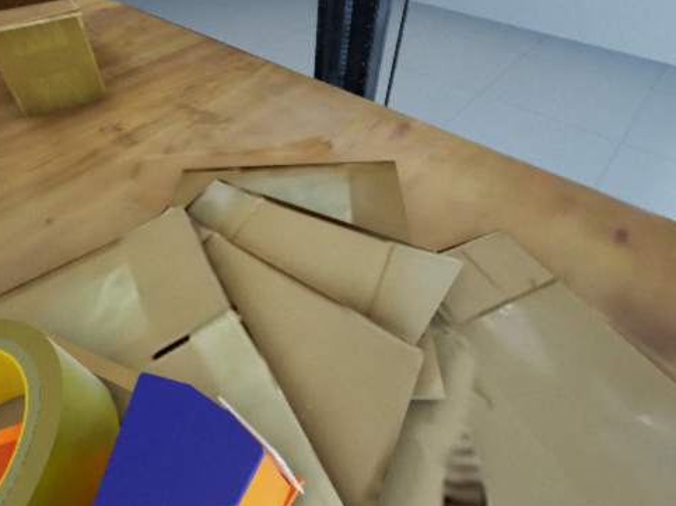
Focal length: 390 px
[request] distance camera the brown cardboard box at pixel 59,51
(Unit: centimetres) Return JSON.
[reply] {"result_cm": 31.0}
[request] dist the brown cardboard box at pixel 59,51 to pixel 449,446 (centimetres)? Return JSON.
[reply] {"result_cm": 43.1}
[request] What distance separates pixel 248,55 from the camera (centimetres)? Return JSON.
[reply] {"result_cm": 44.7}
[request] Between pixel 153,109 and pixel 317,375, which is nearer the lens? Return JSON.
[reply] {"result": "pixel 317,375"}
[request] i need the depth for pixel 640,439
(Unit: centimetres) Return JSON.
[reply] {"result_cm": 21.9}
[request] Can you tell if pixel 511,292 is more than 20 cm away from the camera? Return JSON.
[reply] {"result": true}
